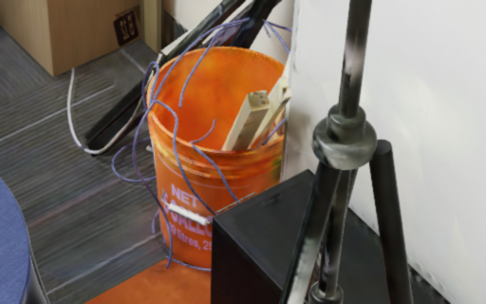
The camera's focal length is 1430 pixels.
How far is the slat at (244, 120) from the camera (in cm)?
251.7
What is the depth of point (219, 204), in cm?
278.6
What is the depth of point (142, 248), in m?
2.98
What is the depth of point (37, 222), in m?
3.03
